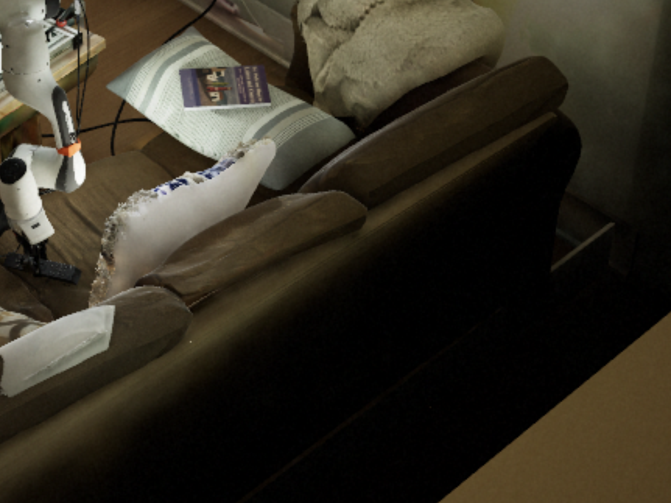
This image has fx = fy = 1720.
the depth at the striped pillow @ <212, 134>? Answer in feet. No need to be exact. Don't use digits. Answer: fifteen feet
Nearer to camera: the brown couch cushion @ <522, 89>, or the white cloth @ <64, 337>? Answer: the white cloth
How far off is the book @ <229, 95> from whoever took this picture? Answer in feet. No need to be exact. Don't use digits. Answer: fifteen feet
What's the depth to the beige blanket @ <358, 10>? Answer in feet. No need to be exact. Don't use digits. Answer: fifteen feet
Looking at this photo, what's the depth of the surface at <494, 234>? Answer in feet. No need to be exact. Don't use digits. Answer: fourteen feet
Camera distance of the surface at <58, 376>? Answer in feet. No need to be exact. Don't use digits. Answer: eleven feet
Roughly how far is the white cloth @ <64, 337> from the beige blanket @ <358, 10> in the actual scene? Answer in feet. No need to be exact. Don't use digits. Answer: five feet
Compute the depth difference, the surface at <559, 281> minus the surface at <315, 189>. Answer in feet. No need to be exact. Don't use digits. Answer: two feet
